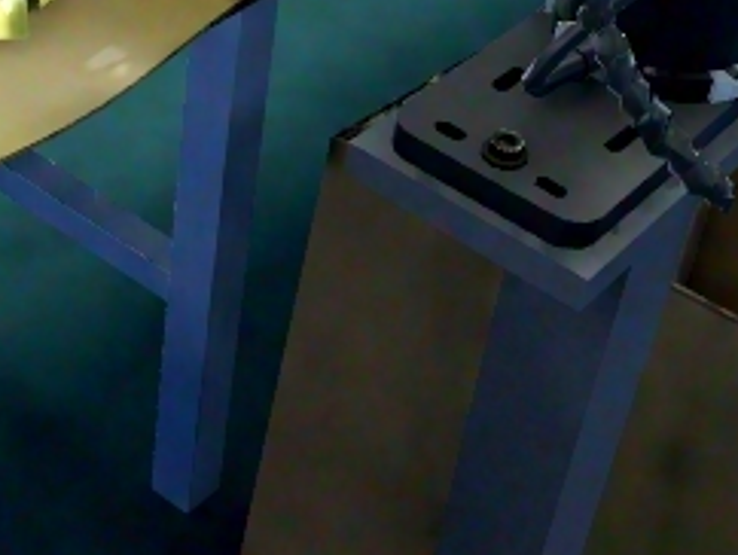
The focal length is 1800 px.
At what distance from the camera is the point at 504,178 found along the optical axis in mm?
508

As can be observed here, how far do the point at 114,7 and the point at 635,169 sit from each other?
176 mm

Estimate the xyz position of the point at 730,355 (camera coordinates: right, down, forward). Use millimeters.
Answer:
(167, 36, 838)

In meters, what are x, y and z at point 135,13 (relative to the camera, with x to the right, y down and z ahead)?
(-0.075, -0.084, 0.572)

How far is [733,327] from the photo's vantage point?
831mm

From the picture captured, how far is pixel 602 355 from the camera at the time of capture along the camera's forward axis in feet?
2.04

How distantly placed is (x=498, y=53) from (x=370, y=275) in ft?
1.23

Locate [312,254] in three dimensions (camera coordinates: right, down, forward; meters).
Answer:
(-0.029, -0.012, 0.935)

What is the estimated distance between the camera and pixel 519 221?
19.96 inches

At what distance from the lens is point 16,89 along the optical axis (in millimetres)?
534

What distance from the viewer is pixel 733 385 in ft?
2.77

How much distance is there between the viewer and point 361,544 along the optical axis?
1013 millimetres

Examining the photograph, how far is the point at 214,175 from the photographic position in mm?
1205

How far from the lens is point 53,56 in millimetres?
549
